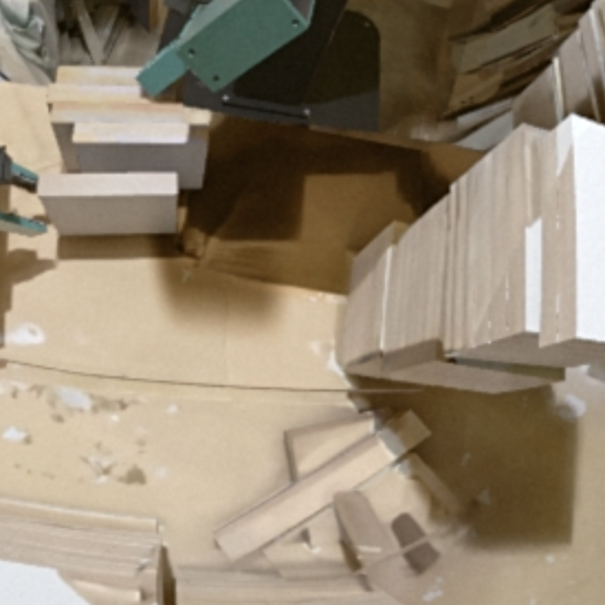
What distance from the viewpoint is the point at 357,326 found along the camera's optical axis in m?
0.55

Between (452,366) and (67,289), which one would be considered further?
(67,289)

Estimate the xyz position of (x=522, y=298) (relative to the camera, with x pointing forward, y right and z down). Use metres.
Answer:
(0.282, 0.111, 0.000)

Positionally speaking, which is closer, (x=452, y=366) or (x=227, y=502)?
(x=452, y=366)

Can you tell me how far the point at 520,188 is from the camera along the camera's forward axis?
29.8cm

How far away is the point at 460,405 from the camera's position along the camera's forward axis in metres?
0.64

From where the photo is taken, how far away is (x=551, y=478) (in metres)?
0.64

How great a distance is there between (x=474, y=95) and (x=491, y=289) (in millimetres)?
1366

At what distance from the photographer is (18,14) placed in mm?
1009

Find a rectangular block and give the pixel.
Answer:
[139,210]

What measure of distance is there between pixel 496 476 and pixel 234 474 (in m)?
0.29

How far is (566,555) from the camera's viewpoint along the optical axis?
62.6cm

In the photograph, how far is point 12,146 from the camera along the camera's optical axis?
0.56 m

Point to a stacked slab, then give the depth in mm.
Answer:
[526,282], 280 mm

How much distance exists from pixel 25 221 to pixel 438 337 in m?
0.35

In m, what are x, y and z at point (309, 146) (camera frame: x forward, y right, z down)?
(0.628, 0.006, -0.172)

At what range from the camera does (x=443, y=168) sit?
2.300ft

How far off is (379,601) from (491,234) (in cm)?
35.1
